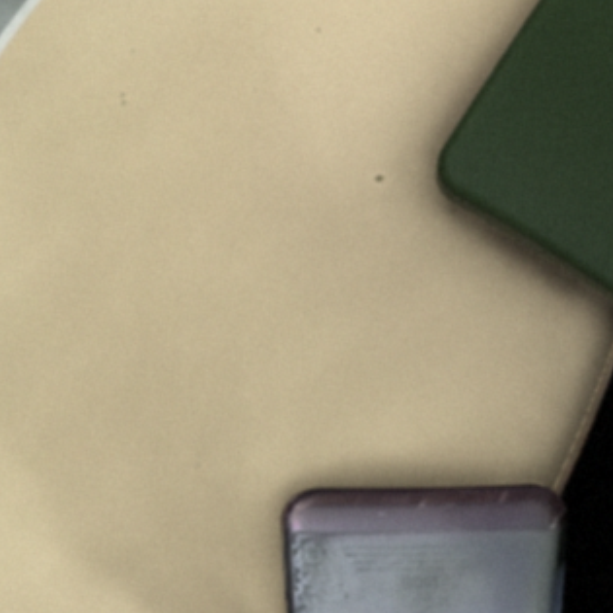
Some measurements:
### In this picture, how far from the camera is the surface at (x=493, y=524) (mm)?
Roughly 111 mm

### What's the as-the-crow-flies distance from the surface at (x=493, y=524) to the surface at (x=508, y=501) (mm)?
Roughly 7 mm

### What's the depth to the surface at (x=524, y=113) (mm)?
Roughly 120 mm

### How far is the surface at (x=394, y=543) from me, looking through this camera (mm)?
Roughly 114 mm

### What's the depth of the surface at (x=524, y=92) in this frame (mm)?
Roughly 121 mm

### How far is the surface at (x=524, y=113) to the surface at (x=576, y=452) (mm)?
Roughly 87 mm

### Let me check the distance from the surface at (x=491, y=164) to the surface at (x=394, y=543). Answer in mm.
Roughly 93 mm

